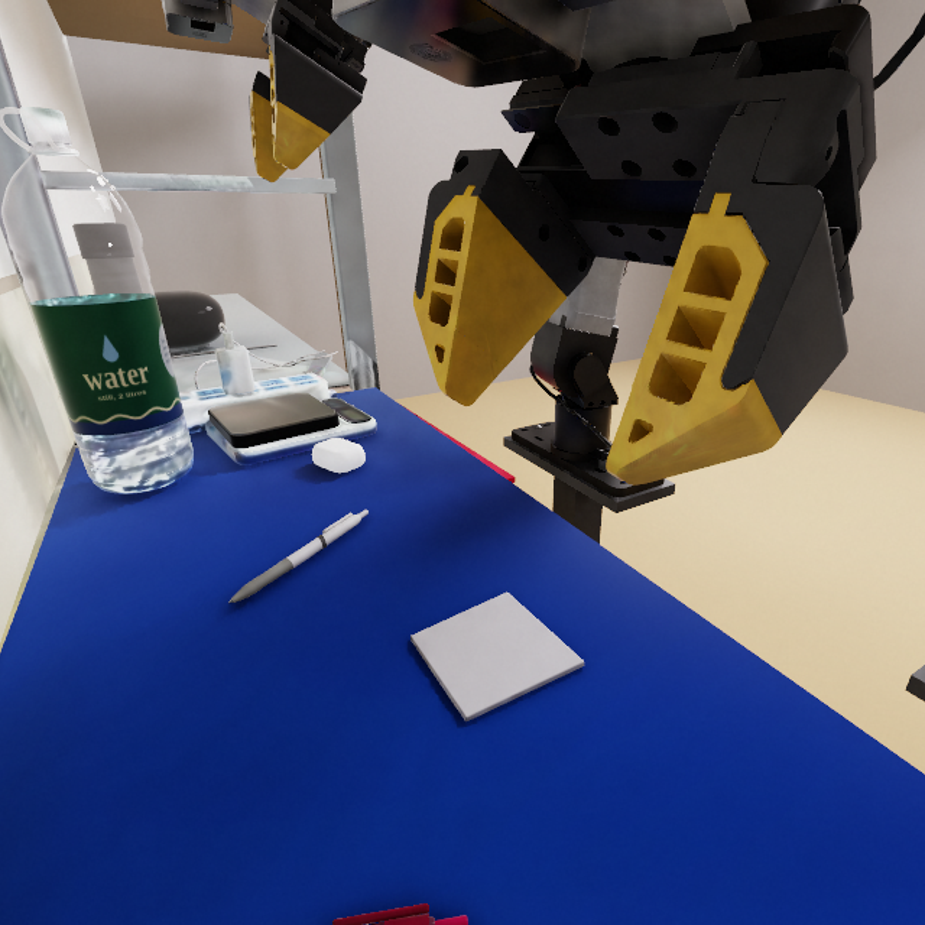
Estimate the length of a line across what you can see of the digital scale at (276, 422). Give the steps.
True size ≈ 19.1 cm
Edge pixels: (212, 438), (365, 413)
Size in pixels = √((365 - 212)² + (438 - 413)²) = 155 px
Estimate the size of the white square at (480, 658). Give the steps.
True size ≈ 8.0 cm
Edge pixels: (437, 679), (547, 627)
Size in pixels = √((547 - 437)² + (679 - 627)²) = 122 px
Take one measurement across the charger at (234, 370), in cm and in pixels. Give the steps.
True size ≈ 8.2 cm
Edge pixels: (227, 332), (239, 392)
Size in pixels = √((239 - 227)² + (392 - 332)²) = 61 px
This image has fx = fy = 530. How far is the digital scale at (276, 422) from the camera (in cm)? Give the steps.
Depth = focal length × true size / size in pixels = 530 × 19.1 / 155 = 65.3 cm
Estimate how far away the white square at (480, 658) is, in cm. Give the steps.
Depth = focal length × true size / size in pixels = 530 × 8.0 / 122 = 34.8 cm
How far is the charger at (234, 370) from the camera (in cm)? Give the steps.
Depth = focal length × true size / size in pixels = 530 × 8.2 / 61 = 71.2 cm
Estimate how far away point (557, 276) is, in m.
0.197
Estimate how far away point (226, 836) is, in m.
0.236
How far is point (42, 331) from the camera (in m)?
0.478
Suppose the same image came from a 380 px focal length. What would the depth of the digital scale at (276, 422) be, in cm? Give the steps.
Depth = focal length × true size / size in pixels = 380 × 19.1 / 155 = 46.8 cm
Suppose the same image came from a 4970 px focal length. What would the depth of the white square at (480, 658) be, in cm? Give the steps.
Depth = focal length × true size / size in pixels = 4970 × 8.0 / 122 = 325.9 cm
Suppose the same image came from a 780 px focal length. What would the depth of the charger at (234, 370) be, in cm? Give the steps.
Depth = focal length × true size / size in pixels = 780 × 8.2 / 61 = 104.9 cm
